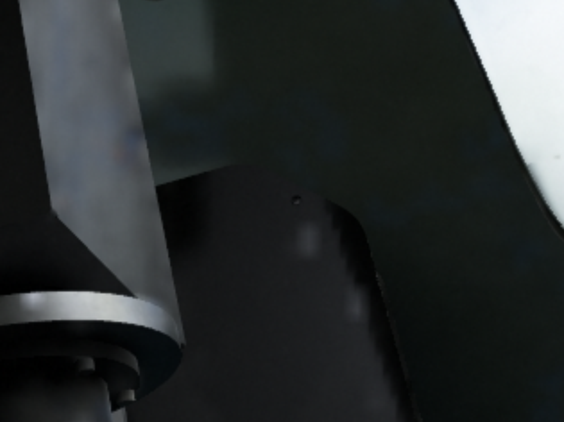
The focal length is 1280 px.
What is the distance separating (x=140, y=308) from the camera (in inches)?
27.33

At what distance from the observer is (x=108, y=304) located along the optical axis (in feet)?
2.217

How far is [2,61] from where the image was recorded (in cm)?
67.4

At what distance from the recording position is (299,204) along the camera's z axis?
1.576m

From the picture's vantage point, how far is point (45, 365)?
2.242 feet

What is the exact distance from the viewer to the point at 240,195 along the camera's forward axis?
159.5 centimetres
